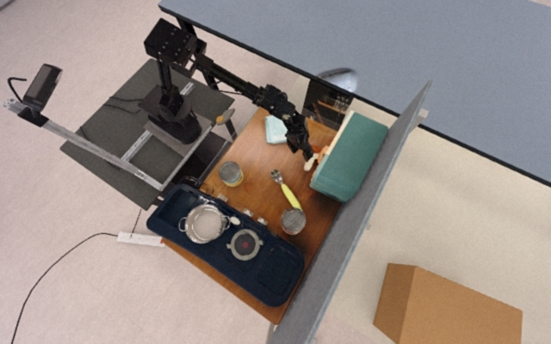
Q: How far does the spot at <116, 285> lie from the point of view of this shot, in cm? Answer in JSON.
A: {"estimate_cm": 124.0}
Q: What's the camera's distance to the pot near <198, 229>, in cm? Answer in JSON.
A: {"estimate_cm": 60.2}
Q: I wonder if the spot at <258, 342> is further away from the camera than the dark blue toy stove near <251, 250>. Answer in JSON.
A: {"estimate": true}
Q: Estimate the camera's range to the tomato sauce can near <294, 222>. Give it in cm. Answer in JSON.
A: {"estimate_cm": 57.3}
